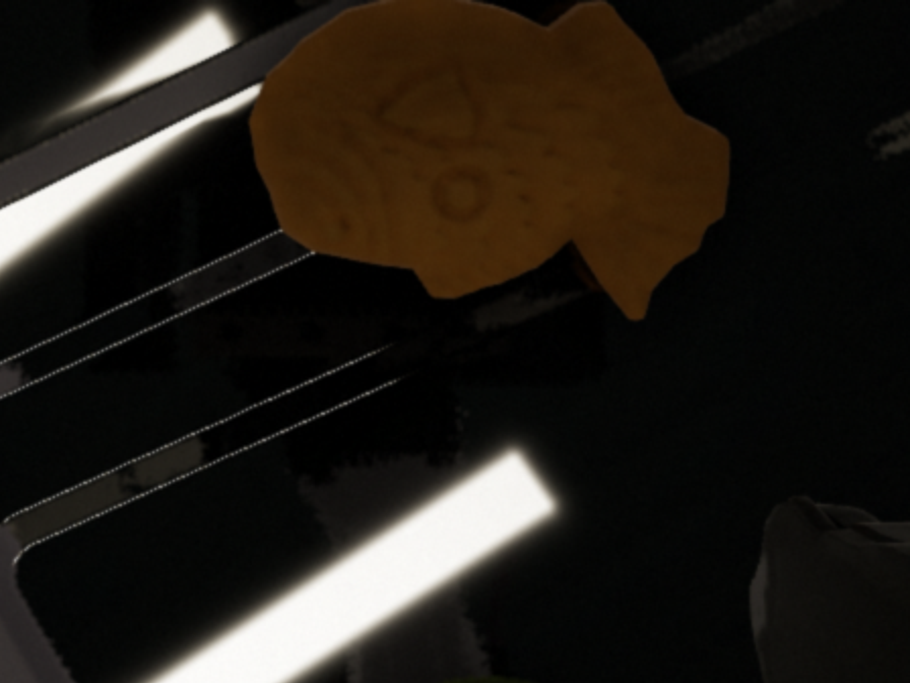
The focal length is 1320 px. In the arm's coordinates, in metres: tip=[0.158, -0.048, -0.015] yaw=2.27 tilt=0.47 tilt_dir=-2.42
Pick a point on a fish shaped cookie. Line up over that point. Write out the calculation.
Fish shaped cookie: at (561, 133)
Where the gripper would land: (328, 276)
Gap right in the picture ≈ 0.027 m
Gap up in the picture ≈ 0.020 m
Picture right, in the arm's axes = (cos(yaw), sin(yaw)) = (cos(2.27), sin(2.27)) = (-0.644, 0.765)
Picture up, in the arm's axes = (-sin(yaw), cos(yaw)) = (-0.765, -0.644)
Move = gap right × picture right + gap up × picture up = 0.027 × (-0.644, 0.765) + 0.020 × (-0.765, -0.644) = (-0.033, 0.008) m
New position = tip + move = (0.158, -0.048) + (-0.033, 0.008) = (0.125, -0.040) m
Distance to move = √((-0.033)² + 0.008²) = 0.034 m
Lined up to begin with (within 0.02 m)? 0.034 ≥ 0.02, so no
